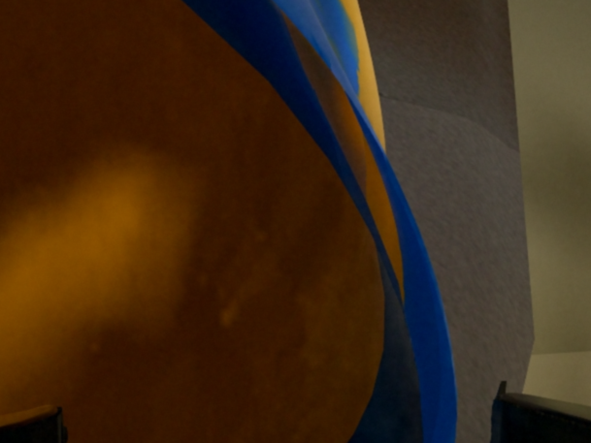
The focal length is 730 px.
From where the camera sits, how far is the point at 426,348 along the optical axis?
109 mm

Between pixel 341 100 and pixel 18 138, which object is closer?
pixel 341 100

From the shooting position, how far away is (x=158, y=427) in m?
0.225

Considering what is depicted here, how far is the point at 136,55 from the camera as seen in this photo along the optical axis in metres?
0.277

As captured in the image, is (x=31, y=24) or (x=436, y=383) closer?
(x=436, y=383)

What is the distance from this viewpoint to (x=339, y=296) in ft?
0.559

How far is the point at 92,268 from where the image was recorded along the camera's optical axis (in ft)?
0.919

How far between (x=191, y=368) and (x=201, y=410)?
2.0 centimetres

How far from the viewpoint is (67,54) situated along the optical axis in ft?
0.941

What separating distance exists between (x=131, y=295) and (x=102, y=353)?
0.024 m

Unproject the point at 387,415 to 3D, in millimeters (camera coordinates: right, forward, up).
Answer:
(15, 119, -31)

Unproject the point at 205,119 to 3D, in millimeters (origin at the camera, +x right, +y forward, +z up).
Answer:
(-31, 256, 35)

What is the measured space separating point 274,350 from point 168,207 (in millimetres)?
86

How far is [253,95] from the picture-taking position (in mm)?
236

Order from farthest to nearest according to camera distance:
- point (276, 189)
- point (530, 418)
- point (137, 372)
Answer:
point (137, 372) → point (276, 189) → point (530, 418)

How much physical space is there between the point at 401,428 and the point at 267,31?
0.067 metres

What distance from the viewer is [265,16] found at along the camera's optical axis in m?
0.073

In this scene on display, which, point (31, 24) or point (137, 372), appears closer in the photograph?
point (137, 372)

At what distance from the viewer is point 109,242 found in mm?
281

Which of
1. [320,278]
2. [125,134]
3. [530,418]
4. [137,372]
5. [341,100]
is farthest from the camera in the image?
[125,134]

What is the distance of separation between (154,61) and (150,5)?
20 millimetres

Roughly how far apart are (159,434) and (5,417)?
0.461 ft

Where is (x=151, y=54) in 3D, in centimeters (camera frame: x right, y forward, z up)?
(-5.3, 27.3, 6.2)
